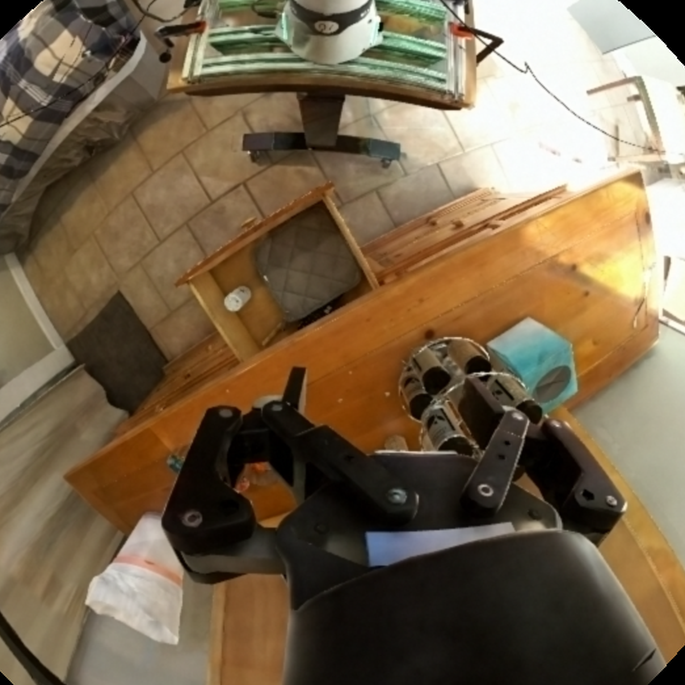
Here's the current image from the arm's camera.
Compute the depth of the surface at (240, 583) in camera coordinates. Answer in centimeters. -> approximately 55.4 cm
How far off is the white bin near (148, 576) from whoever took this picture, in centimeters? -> approximately 48.8 cm
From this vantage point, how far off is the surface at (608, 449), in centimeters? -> approximately 51.2 cm
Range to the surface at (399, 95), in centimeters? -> approximately 48.6 cm
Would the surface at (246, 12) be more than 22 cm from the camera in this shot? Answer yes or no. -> yes
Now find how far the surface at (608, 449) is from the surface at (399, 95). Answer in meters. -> approximately 0.880 m
